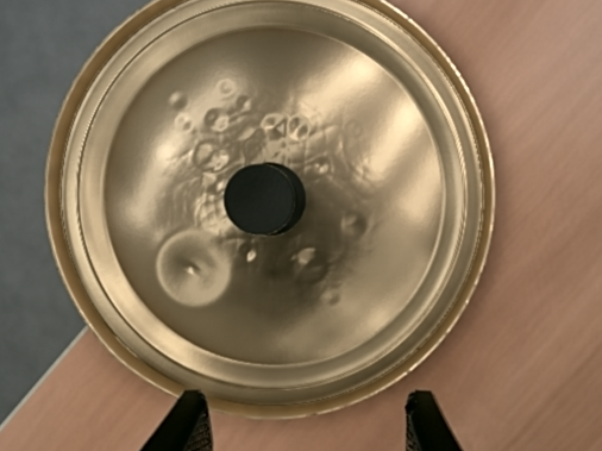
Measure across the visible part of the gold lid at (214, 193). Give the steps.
Real size ≈ 17.3 cm
Edges: (44, 193), (494, 193)
Size in pixels = 494 - 44 = 450 px
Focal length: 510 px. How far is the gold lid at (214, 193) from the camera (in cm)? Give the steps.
Distance = focal length * real size / size in pixels = 510 * 17.3 / 450 = 19.6 cm
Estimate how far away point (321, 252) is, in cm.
19.2
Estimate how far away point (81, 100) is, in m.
0.193
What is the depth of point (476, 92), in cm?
19.8
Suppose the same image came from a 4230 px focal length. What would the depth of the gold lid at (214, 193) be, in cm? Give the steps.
Distance = focal length * real size / size in pixels = 4230 * 17.3 / 450 = 162.6 cm
